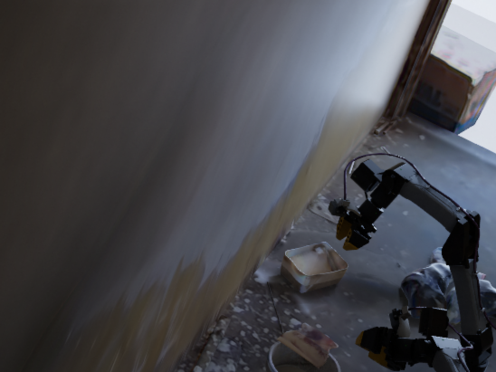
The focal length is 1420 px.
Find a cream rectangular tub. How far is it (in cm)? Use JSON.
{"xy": [319, 264], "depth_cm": 399.8}
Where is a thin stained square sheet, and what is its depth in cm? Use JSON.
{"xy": [315, 347], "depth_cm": 343.2}
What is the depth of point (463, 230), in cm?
362.7
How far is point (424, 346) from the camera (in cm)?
321.4
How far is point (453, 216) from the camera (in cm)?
365.4
